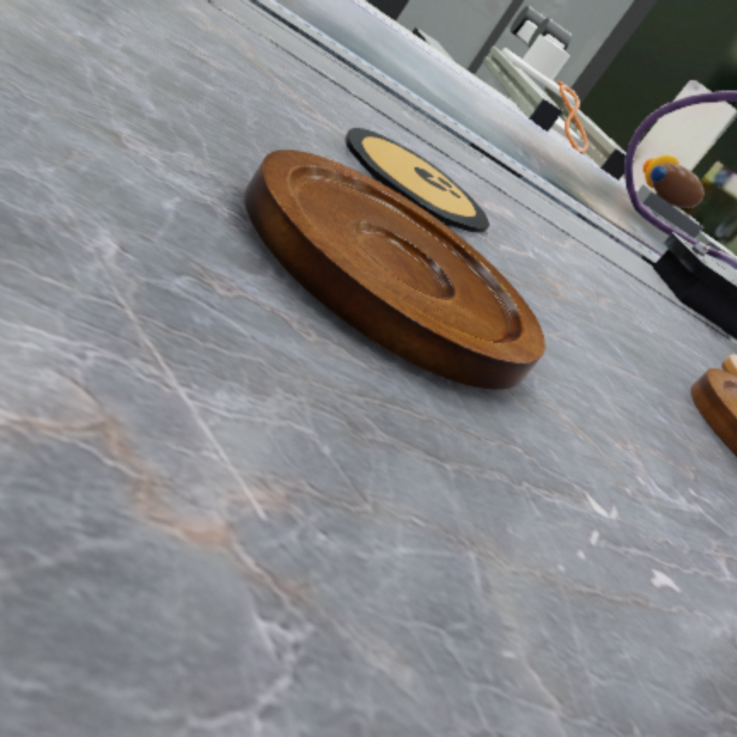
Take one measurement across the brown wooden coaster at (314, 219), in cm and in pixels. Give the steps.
Actual size ≈ 10.1 cm
Edges: (252, 178), (533, 365)
Size in pixels = √((533 − 252)² + (365 − 178)²) = 338 px
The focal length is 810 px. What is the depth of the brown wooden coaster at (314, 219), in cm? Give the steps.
Distance = focal length × actual size / size in pixels = 810 × 10.1 / 338 = 24.2 cm
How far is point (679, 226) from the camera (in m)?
0.99
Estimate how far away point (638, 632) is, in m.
0.18
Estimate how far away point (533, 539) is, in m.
0.19
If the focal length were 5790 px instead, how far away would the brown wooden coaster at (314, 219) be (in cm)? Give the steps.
Distance = focal length × actual size / size in pixels = 5790 × 10.1 / 338 = 173.0 cm
